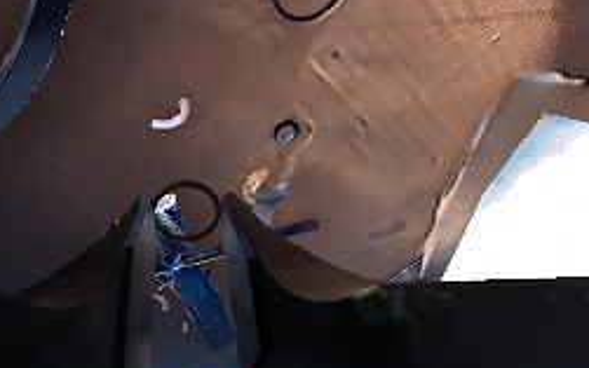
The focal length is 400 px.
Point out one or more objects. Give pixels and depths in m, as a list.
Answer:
- thin metal bar (184,261): 0.245 m

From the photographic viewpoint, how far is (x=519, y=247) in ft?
0.944

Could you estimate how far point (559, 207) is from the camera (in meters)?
0.258

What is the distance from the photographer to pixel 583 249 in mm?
275

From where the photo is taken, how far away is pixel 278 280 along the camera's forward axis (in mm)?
73

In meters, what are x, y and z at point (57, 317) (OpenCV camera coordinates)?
(-0.029, 0.016, 0.041)

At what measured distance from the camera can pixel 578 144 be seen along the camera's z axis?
228 millimetres

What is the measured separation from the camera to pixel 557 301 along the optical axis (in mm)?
37

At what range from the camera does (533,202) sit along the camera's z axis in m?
0.260

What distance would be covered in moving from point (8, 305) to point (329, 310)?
0.112 ft

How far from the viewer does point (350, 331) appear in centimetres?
4.2

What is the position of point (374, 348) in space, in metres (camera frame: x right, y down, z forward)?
(0.006, 0.015, 0.037)
